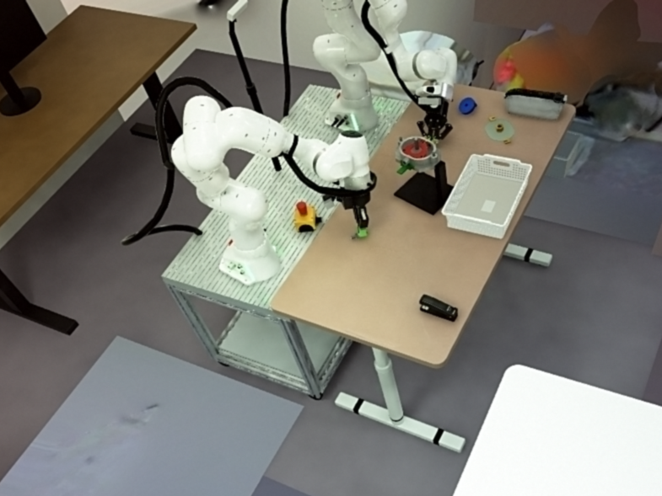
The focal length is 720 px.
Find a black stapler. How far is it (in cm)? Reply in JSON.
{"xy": [427, 307], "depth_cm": 218.3}
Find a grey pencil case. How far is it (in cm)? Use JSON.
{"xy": [524, 98], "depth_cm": 261.3}
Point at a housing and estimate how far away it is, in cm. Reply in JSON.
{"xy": [417, 161], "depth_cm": 231.0}
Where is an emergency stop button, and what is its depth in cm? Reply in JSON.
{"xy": [306, 224], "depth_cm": 260.4}
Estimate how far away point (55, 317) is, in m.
3.412
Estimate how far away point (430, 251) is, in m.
2.331
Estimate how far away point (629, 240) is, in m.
3.242
